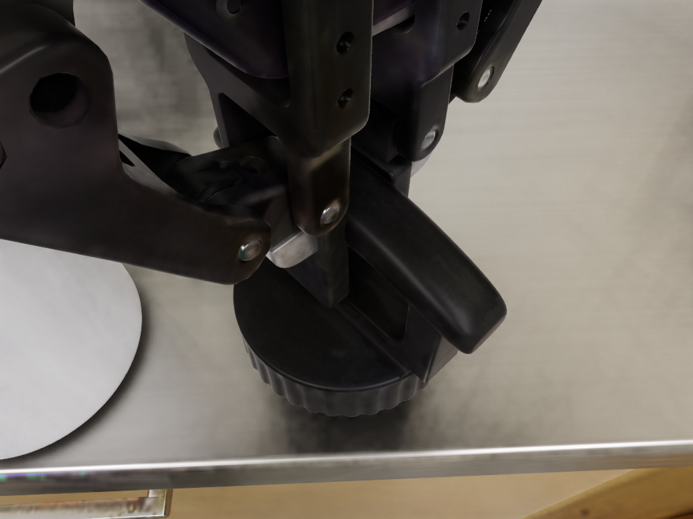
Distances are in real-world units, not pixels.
Point x=671, y=142 lies at a distance from point x=19, y=415 of about 11.7 inches.
Between point x=300, y=508 and point x=153, y=349, the one closer to the camera is point x=153, y=349.
Point x=671, y=142 has a depth from the camera of 10.5 inches.
Measured from the camera, point x=409, y=511 is 21.9 inches away.
From the lens, point x=19, y=415 is about 6.5 inches away.
